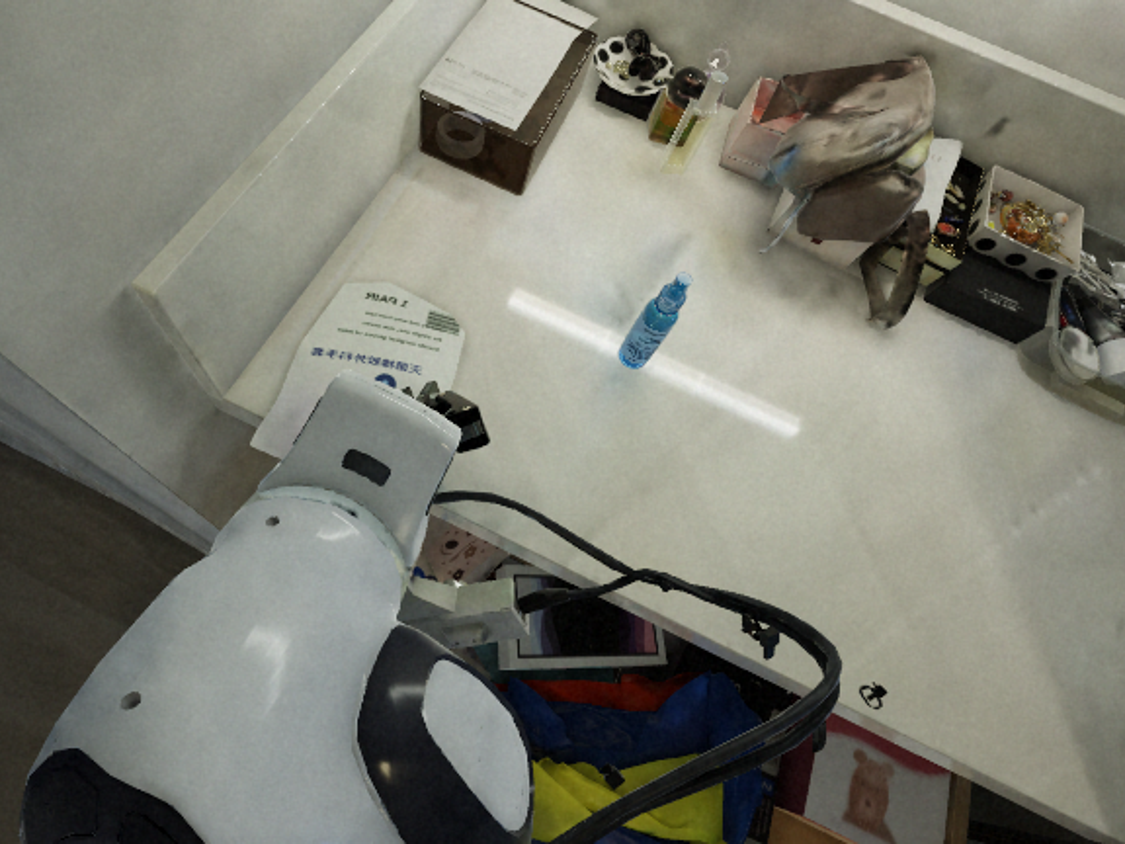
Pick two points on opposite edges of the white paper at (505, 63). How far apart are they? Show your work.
Real size ≈ 10.8 cm
Edges: (461, 34), (542, 88)
Size in the image = √((542 − 461)² + (88 − 34)²) = 97 px
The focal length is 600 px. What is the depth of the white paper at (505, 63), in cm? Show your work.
Depth = focal length × real size / size in the image = 600 × 10.8 / 97 = 66.8 cm
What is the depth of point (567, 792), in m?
0.54
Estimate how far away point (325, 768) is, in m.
0.19
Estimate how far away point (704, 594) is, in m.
0.30
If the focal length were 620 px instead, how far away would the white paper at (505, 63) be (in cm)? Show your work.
Depth = focal length × real size / size in the image = 620 × 10.8 / 97 = 69.0 cm
